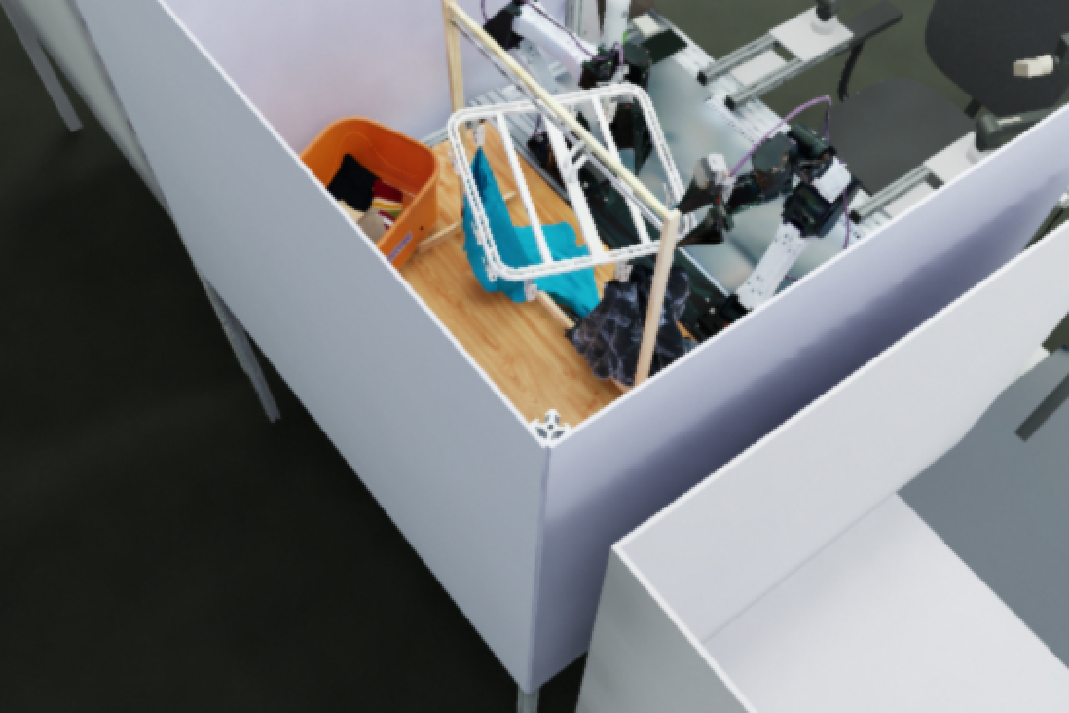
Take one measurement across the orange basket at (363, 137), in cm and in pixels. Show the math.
Real span: about 30.1 cm
Edge pixels: (336, 120), (430, 228)
Span in the image = sqrt((430 - 336)^2 + (228 - 120)^2) = 143 px
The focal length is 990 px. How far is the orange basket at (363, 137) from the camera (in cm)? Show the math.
Distance from the camera = focal length * real span / span in the image = 990 * 30.1 / 143 = 208.4 cm
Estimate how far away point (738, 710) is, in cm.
86.6
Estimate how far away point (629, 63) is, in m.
1.898
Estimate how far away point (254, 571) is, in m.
2.620
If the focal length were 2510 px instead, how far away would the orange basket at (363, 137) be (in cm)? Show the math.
Distance from the camera = focal length * real span / span in the image = 2510 * 30.1 / 143 = 528.3 cm
